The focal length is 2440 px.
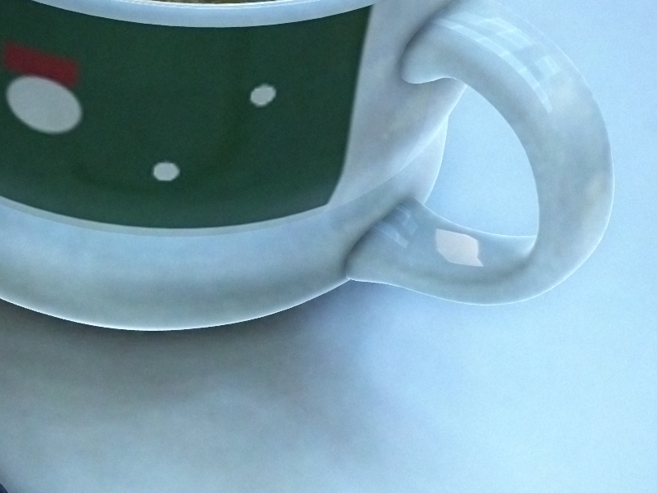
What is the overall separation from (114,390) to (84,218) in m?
0.045

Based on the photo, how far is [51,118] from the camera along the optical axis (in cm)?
37.8

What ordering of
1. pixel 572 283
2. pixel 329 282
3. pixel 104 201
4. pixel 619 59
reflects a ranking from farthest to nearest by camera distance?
pixel 619 59 > pixel 572 283 > pixel 329 282 > pixel 104 201

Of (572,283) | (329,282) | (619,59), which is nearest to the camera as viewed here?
(329,282)

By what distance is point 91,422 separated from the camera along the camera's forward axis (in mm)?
421

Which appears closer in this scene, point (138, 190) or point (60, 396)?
point (138, 190)

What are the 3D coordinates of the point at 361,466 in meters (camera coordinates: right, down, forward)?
(0.006, 0.038, 0.422)

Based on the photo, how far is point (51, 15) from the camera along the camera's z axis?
364 millimetres

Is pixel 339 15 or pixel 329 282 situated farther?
pixel 329 282

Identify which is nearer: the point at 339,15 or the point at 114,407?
the point at 339,15

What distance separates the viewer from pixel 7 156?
38.6cm

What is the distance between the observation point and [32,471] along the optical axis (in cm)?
41.2

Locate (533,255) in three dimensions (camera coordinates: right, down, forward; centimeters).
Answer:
(3.3, 0.2, 39.4)

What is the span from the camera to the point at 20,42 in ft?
1.213

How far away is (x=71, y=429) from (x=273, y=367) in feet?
0.129

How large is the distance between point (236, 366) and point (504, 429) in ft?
0.161

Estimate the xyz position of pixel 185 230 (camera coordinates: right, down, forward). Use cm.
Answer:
(-2.3, -0.3, 39.6)

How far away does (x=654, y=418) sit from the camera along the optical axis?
43.9 centimetres

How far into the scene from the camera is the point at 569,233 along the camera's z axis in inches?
15.30

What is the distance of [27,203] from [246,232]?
36 millimetres

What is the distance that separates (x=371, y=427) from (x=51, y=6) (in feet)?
0.348

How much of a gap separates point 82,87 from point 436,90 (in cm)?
6.3

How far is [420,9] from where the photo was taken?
1.254 feet
